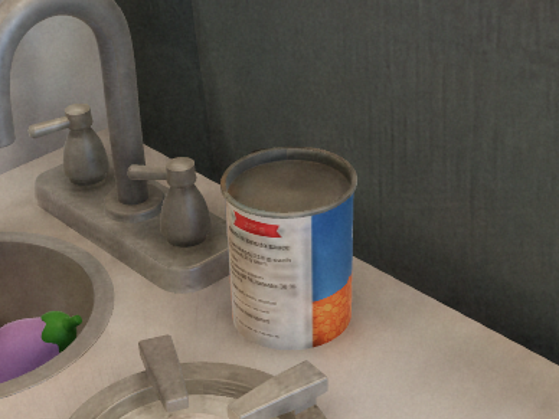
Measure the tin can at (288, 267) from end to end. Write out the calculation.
Real size ≈ 10.3 cm
Edge pixels: (288, 146), (288, 349)
Size in pixels = 349 − 146 = 203 px
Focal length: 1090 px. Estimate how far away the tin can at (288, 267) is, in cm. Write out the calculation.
Depth = focal length × real size ÷ size in pixels = 1090 × 10.3 ÷ 203 = 55.3 cm
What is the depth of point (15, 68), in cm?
70.5
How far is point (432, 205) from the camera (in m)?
0.62
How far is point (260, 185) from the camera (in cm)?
54.2
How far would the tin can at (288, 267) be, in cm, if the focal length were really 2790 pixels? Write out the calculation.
Depth = focal length × real size ÷ size in pixels = 2790 × 10.3 ÷ 203 = 141.6 cm
